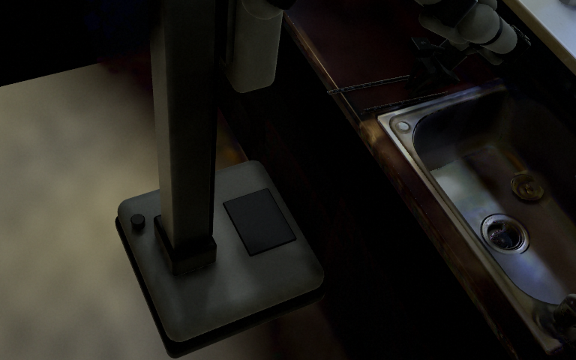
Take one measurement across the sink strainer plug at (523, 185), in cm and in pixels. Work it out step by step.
Physical size ≈ 7.8 cm
Opposite edges: (514, 176), (537, 199)
Size in pixels = √((537 − 514)² + (199 − 176)²) = 33 px
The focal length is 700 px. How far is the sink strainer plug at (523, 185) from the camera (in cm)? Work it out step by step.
Distance = focal length × physical size ÷ size in pixels = 700 × 7.8 ÷ 33 = 165.5 cm
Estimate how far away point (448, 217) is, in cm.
138.8
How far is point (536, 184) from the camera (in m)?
1.692
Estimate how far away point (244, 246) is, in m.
1.990
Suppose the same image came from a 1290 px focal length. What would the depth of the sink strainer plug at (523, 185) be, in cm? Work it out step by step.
Distance = focal length × physical size ÷ size in pixels = 1290 × 7.8 ÷ 33 = 304.9 cm
